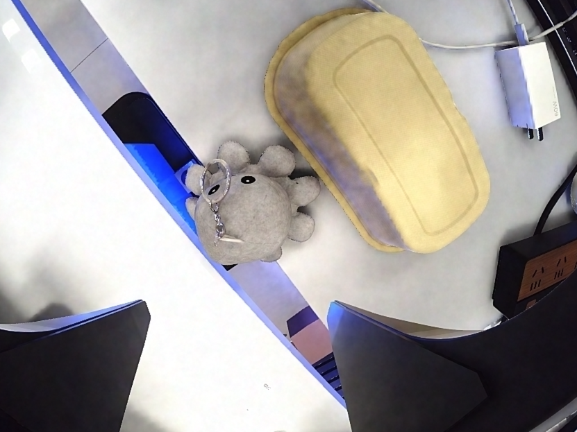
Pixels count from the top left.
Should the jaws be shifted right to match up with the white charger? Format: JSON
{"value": true}
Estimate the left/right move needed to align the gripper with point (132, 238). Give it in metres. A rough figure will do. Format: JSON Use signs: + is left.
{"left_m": 0.08}
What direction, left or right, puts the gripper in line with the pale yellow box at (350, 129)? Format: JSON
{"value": "right"}
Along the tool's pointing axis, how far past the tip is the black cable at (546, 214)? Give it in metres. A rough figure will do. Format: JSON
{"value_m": 0.11}
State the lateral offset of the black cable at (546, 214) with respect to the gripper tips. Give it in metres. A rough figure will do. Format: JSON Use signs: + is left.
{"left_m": -0.30}
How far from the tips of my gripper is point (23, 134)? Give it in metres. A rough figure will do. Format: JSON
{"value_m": 0.21}
